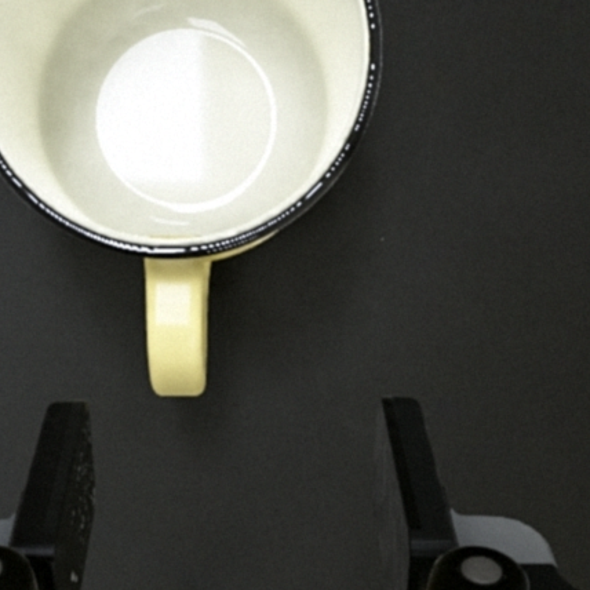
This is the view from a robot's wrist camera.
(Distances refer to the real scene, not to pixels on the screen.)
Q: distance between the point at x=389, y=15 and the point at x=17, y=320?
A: 14.5 centimetres
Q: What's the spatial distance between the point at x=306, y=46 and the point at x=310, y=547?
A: 14.8 centimetres
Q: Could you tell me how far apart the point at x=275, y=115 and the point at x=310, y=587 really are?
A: 14.2 centimetres
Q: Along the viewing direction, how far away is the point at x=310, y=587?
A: 33.2 centimetres
